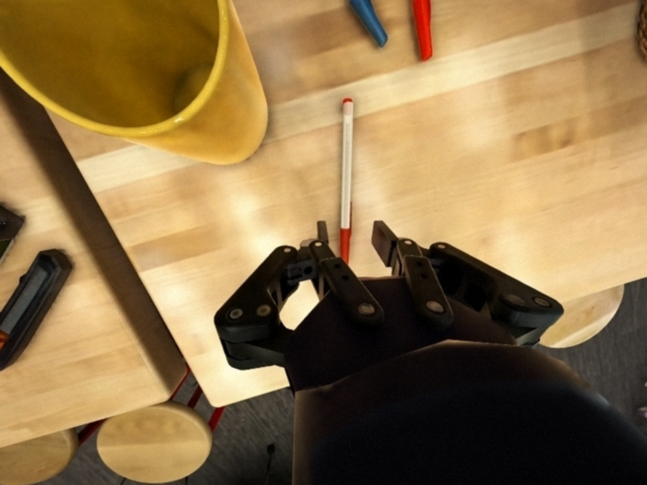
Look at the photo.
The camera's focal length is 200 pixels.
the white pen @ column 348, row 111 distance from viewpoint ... 164 millimetres.
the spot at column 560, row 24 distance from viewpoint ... 172 millimetres.
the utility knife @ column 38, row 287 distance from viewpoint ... 175 millimetres.
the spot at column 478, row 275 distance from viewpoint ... 98 millimetres.
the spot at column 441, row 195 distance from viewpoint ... 198 millimetres.
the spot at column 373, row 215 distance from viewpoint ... 197 millimetres.
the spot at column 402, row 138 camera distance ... 183 millimetres.
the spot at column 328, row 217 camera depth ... 194 millimetres.
